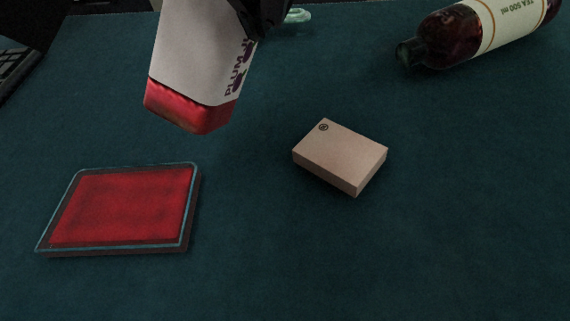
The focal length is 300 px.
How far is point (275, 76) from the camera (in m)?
0.387
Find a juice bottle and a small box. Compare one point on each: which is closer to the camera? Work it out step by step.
Juice bottle: pixel (197, 67), depth ≈ 20.0 cm
Small box: pixel (318, 149), depth ≈ 28.0 cm
Depths: 20.0 < 28.0
Closer to the camera: juice bottle
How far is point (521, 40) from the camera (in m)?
0.376
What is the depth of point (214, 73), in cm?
20.0
